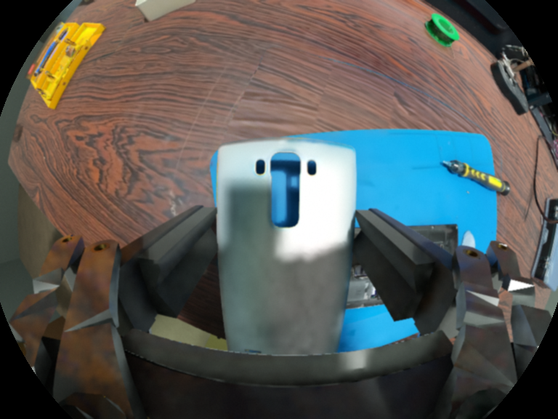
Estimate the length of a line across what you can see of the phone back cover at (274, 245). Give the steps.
Actual size ≈ 6.8 cm
Endpoints: (217, 245), (352, 245)
Size in pixels = 352 − 217 = 135 px
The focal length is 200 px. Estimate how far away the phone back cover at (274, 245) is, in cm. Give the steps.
Distance = focal length × actual size / size in pixels = 200 × 6.8 / 135 = 10.1 cm
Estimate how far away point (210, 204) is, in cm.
14.9
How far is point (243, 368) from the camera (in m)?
0.02
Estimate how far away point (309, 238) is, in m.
0.10
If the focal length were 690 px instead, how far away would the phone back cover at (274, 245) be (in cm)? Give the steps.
Distance = focal length × actual size / size in pixels = 690 × 6.8 / 135 = 34.8 cm
